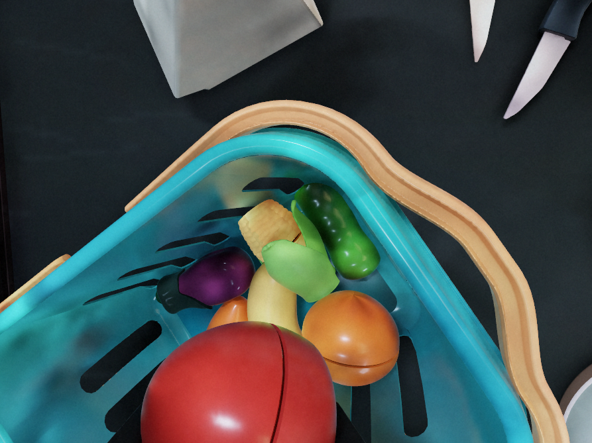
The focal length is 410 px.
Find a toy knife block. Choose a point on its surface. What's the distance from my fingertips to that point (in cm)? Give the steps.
Where the fingertips would meet: at (234, 413), depth ≈ 12.5 cm
Toy knife block: at (250, 6), depth ≈ 19.1 cm
Ahead = object depth - fingertip depth = 19.1 - 12.5 = 6.6 cm
Right of the fingertips ≈ 0.2 cm
Down from the fingertips ≈ -15.2 cm
Distance = √(ahead² + right² + down²) = √(6.6² + 0.2² + (-15.2)²) = 16.6 cm
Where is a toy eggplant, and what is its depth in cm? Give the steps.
Position in the image: (191, 287)
Edges: (162, 305), (252, 260)
Span in the image = √((252 - 162)² + (305 - 260)²) = 101 px
True span ≈ 7.3 cm
Distance = focal length × true span / span in the image = 410 × 7.3 / 101 = 29.6 cm
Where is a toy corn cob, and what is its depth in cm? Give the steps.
Position in the image: (293, 265)
Edges: (258, 204), (325, 295)
Span in the image = √((325 - 258)² + (295 - 204)²) = 113 px
True span ≈ 7.2 cm
Distance = focal length × true span / span in the image = 410 × 7.2 / 113 = 26.1 cm
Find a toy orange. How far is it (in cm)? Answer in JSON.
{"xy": [362, 345], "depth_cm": 22.8}
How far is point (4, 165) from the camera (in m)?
0.36
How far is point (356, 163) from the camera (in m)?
0.16
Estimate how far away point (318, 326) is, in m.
0.24
